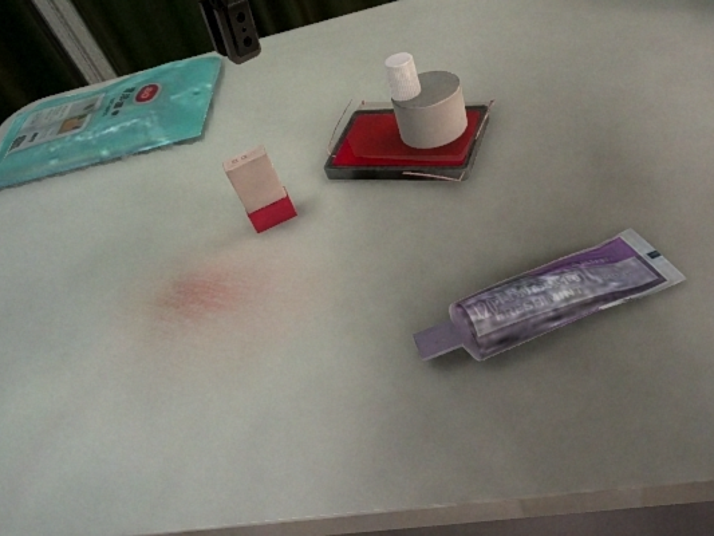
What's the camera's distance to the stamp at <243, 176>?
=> 0.477 meters
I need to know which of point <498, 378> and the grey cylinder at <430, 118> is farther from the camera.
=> the grey cylinder at <430, 118>
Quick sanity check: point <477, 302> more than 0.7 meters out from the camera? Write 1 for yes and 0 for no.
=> 0
